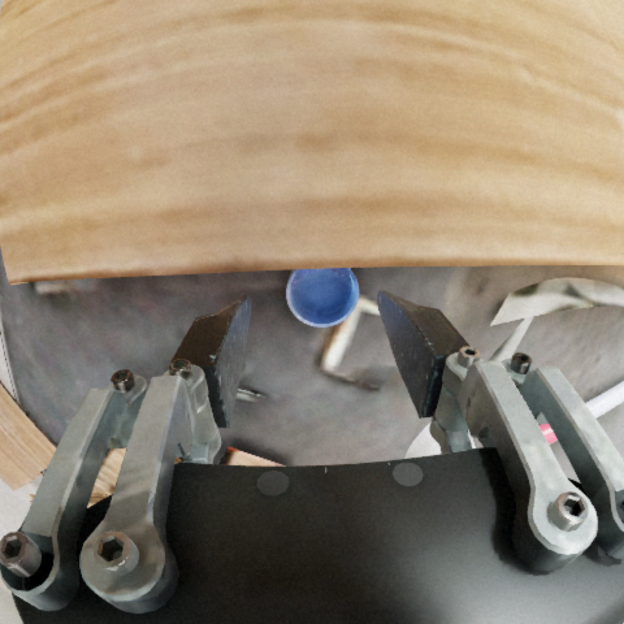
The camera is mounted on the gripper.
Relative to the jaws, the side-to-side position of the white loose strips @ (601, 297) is 17.5 cm to the right.
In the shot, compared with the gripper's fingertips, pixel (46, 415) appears lower.
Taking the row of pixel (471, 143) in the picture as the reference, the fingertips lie below it.
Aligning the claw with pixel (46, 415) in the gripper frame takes 19.1 cm to the left and 9.3 cm down.
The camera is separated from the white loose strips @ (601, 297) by 14.7 cm.
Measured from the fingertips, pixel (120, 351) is 11.3 cm away.
